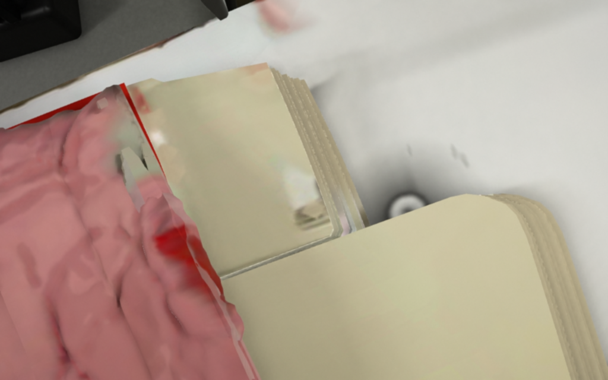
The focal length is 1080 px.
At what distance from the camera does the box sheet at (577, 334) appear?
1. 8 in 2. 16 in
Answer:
2
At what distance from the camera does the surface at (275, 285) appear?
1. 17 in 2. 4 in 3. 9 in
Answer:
1
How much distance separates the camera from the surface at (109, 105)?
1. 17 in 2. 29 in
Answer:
1
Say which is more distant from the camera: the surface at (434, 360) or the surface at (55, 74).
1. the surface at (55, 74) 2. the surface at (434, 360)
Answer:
1
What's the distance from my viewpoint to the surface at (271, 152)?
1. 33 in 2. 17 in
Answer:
2
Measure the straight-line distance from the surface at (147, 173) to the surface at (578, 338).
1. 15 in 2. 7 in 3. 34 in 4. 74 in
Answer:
2
